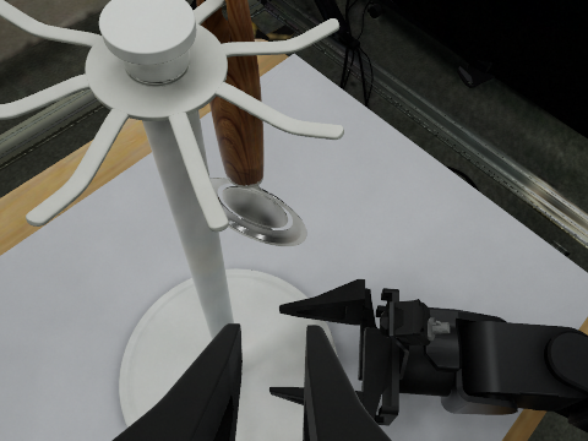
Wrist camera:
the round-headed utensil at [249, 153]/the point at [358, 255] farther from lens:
the point at [358, 255]
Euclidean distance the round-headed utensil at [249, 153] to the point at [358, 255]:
0.359 m
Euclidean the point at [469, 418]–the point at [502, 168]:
1.003 m
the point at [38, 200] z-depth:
0.625 m
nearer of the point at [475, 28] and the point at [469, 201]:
the point at [469, 201]
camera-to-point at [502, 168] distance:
1.367 m
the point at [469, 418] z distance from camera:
0.505 m
